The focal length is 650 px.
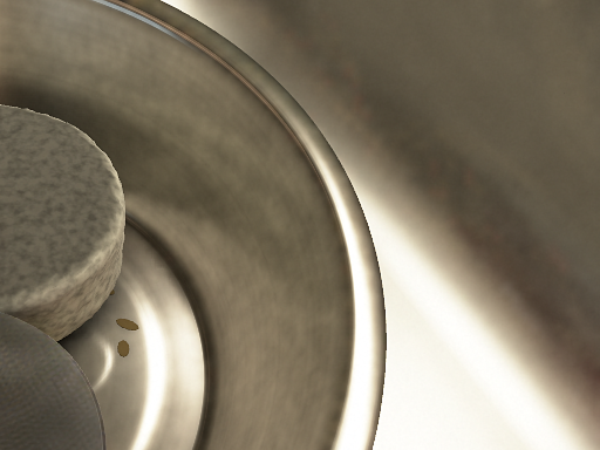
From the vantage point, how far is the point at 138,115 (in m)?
0.25

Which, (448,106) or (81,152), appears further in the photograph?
(448,106)

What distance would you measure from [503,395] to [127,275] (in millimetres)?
161

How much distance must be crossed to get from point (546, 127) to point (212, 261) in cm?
14.5

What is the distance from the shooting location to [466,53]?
28.4cm

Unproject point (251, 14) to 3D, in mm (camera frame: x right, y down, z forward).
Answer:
(-26, -114, 354)

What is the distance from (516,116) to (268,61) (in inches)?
5.35

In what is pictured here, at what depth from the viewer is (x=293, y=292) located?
0.21 metres

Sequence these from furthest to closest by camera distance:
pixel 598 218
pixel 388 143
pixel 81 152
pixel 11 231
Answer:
1. pixel 388 143
2. pixel 598 218
3. pixel 81 152
4. pixel 11 231

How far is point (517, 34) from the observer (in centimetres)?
26.2

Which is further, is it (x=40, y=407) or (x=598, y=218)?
(x=598, y=218)

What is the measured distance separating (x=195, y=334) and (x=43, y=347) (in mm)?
72

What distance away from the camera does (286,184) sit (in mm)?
215

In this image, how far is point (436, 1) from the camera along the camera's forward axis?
0.943 ft

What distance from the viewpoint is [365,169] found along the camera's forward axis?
1.038 ft

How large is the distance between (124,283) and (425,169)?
14.7cm

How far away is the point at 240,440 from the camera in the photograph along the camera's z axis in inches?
7.99

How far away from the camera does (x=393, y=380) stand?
263 mm

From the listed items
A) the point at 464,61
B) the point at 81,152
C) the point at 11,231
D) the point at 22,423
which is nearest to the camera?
the point at 22,423

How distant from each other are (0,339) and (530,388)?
0.20 meters

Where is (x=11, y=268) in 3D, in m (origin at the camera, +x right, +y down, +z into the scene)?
(-0.088, 0.013, 0.199)

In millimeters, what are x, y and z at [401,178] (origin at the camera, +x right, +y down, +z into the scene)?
(48, -22, 311)

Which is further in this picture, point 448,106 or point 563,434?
point 448,106
